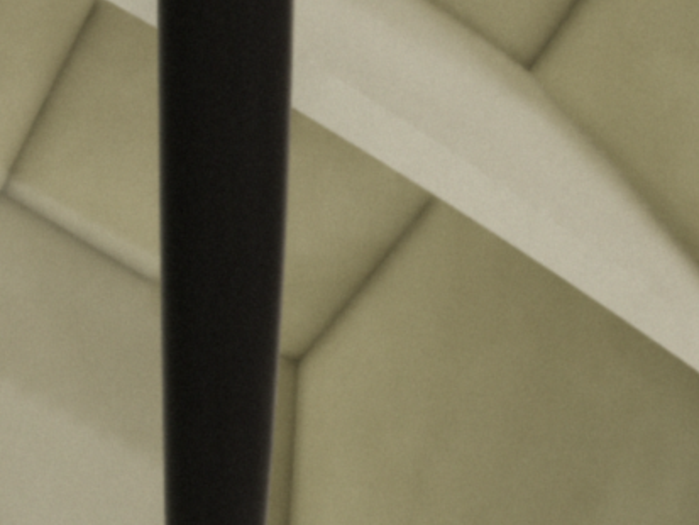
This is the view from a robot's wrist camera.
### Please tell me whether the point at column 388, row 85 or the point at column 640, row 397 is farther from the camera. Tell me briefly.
The point at column 640, row 397, I'd say.

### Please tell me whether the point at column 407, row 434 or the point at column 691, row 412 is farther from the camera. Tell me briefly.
The point at column 407, row 434, I'd say.

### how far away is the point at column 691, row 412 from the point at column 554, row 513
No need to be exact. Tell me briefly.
About 6 cm.

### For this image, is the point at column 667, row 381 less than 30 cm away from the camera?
Yes

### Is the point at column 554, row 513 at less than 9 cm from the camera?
No

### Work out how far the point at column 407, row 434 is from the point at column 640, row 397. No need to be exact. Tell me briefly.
About 14 cm, straight-line.

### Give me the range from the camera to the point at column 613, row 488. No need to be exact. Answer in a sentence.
It's 22 cm away.

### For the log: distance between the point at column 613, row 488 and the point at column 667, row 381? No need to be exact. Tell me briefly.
Estimated: 4 cm.

